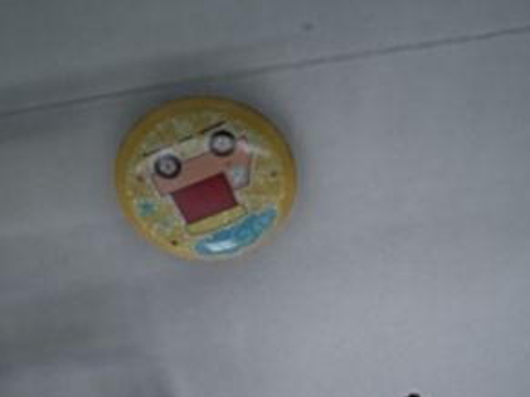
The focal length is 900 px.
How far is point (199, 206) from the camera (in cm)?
21.1
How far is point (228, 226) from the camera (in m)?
0.215
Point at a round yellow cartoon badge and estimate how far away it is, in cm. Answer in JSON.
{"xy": [188, 168], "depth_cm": 20.6}
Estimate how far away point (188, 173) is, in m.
0.206
